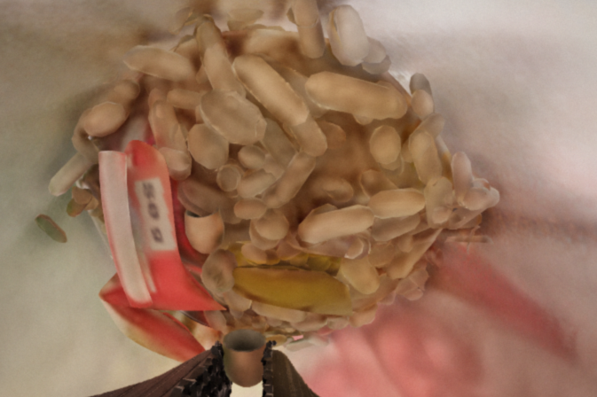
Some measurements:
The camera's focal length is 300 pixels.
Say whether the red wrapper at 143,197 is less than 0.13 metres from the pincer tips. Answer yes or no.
Yes.
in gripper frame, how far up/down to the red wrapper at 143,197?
Up by 0.046 metres.
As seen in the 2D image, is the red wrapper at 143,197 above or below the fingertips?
Above.
